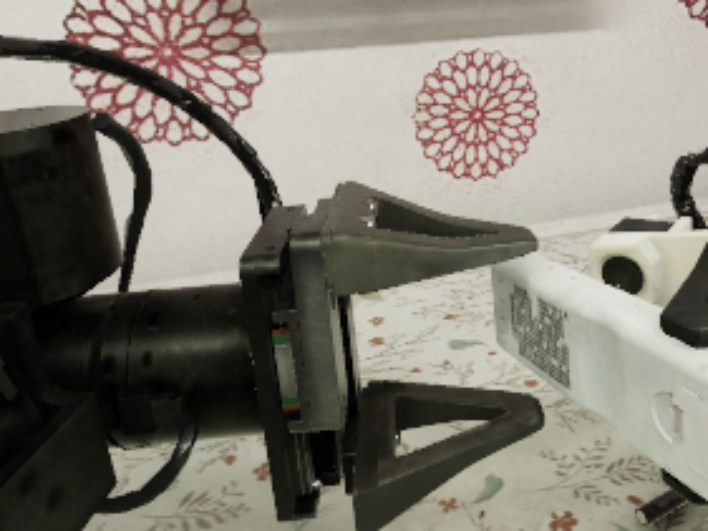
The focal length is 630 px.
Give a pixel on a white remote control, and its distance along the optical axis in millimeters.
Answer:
(608, 343), 211 millimeters

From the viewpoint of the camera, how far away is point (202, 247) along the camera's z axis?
790 mm

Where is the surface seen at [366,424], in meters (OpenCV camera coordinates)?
(0.009, 0.061, 0.270)

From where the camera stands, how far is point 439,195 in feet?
2.66

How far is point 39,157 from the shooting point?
209mm

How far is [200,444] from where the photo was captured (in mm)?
503

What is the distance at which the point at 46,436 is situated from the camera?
0.20 meters

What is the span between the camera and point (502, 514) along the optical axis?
39.6cm

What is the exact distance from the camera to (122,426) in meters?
0.24

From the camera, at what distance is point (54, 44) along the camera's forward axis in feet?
0.94
